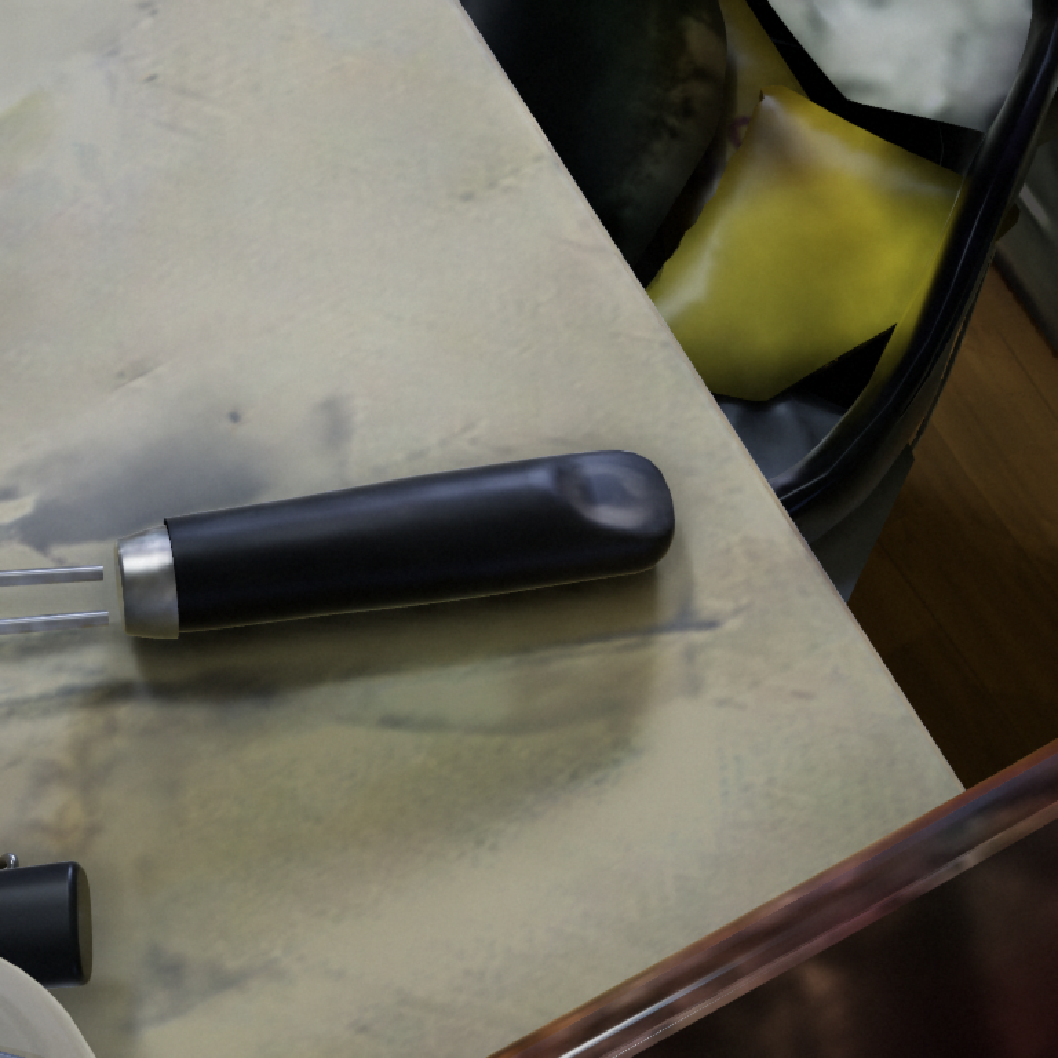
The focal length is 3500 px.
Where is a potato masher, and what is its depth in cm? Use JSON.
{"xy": [599, 515], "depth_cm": 80.6}
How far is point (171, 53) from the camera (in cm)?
86.3
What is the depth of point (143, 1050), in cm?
78.9
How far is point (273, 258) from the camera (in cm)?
84.7
